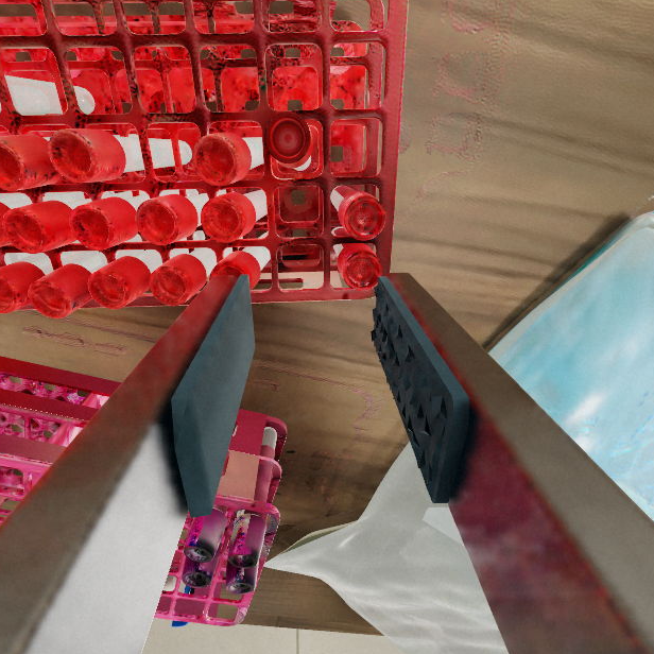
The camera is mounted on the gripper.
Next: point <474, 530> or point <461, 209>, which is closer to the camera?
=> point <474, 530>
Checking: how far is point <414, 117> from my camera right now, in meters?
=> ~0.188 m
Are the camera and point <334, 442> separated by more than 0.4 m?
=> no
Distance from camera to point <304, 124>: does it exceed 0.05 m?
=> yes
